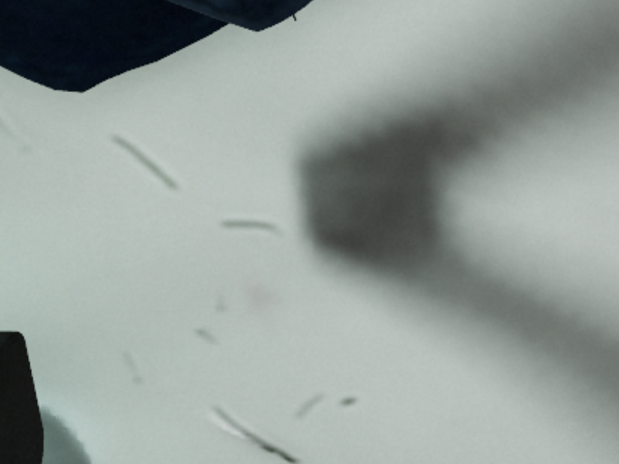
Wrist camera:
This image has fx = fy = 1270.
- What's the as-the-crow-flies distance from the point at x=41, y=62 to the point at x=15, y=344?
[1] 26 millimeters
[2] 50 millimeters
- [1]
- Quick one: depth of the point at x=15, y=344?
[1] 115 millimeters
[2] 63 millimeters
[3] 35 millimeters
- [1]
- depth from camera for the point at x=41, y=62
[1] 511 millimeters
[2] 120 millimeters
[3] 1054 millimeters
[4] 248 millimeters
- [2]
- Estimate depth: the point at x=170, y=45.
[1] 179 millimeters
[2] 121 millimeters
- [2]
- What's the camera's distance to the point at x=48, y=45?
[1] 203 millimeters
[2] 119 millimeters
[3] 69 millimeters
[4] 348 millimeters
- [2]
